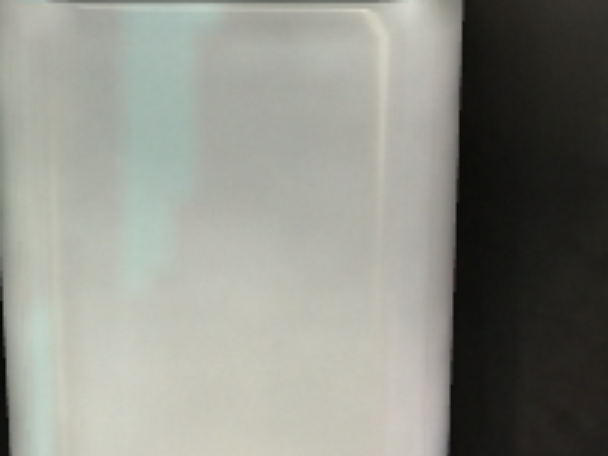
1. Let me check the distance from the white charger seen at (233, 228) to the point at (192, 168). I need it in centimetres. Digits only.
0.6
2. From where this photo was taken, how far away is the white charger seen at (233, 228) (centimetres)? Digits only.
13.7
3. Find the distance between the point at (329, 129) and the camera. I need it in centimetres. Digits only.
13.4
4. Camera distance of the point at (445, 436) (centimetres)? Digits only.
15.0
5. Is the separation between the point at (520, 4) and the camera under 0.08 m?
no
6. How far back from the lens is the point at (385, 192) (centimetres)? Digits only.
13.7
